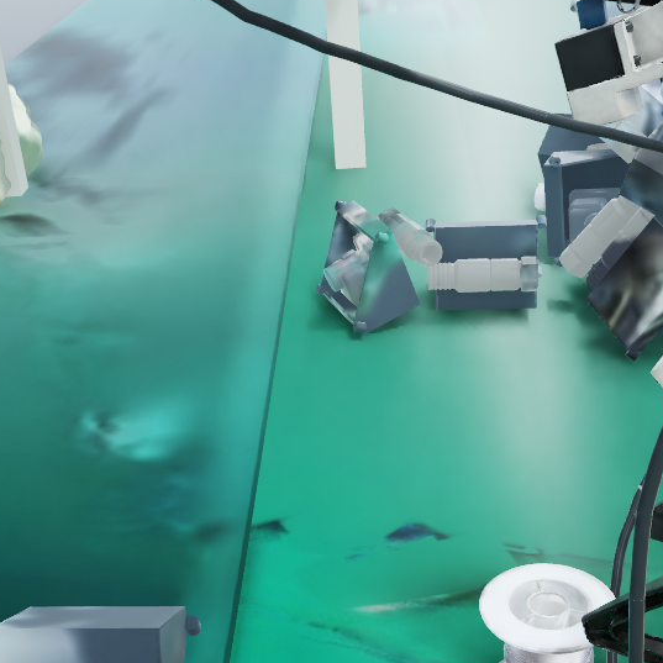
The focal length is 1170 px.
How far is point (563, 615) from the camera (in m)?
0.548
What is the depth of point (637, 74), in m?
0.553
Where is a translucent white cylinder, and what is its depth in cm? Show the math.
Pixel: (492, 279)
Edge pixels: (486, 221), (488, 309)
Size in the image = √((488 - 486)² + (309 - 221)²) = 88 px
Physical size ≈ 7.7 cm
Depth = focal length × physical size / size in the image = 1170 × 7.7 / 88 = 102.4 cm
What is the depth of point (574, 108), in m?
0.574
